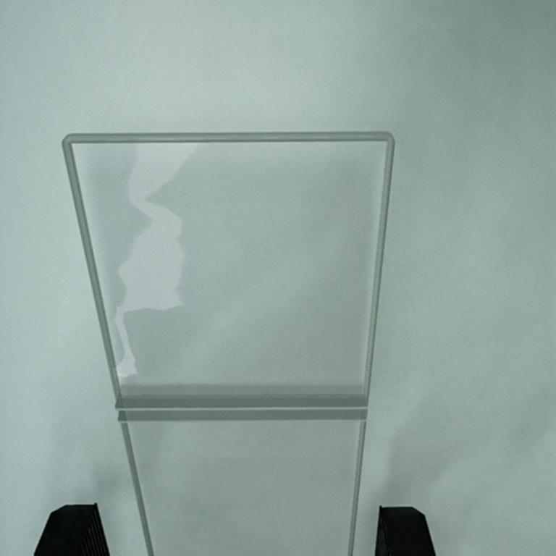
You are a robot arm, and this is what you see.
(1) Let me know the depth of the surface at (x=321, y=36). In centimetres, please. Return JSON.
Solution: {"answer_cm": 8.9}
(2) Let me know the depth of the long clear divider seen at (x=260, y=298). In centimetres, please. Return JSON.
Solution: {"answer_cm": 10.7}
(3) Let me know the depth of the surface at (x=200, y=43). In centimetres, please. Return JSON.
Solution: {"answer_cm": 9.0}
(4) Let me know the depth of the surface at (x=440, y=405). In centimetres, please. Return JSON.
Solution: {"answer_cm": 12.6}
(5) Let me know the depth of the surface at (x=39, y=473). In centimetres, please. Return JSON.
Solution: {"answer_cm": 13.6}
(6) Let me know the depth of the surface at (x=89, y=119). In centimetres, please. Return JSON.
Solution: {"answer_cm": 9.5}
